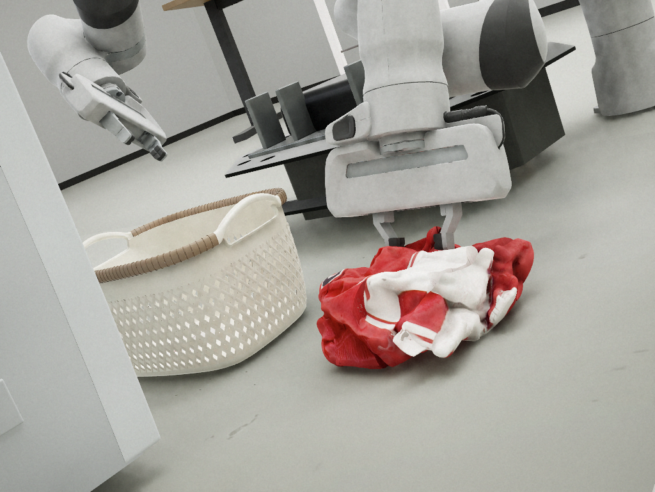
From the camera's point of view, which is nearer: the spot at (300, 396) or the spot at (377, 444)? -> the spot at (377, 444)
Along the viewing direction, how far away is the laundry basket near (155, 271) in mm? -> 888 mm
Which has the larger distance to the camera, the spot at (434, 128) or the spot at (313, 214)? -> the spot at (313, 214)
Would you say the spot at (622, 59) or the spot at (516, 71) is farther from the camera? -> the spot at (622, 59)
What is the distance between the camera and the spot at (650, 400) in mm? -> 560 mm
